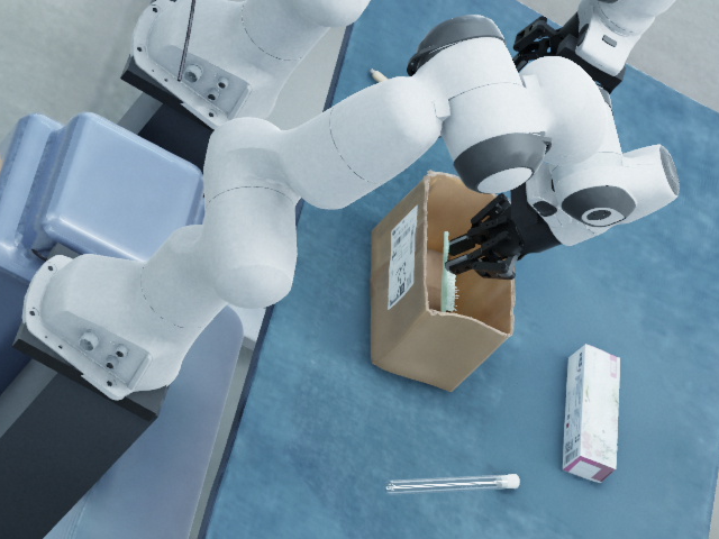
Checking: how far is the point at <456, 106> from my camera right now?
about 3.92 m

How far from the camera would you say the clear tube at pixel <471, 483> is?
about 4.49 m

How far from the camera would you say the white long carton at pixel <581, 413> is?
about 4.62 m

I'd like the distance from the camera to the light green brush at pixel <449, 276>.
about 4.55 m

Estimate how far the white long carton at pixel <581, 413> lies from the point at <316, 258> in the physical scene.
about 0.43 m

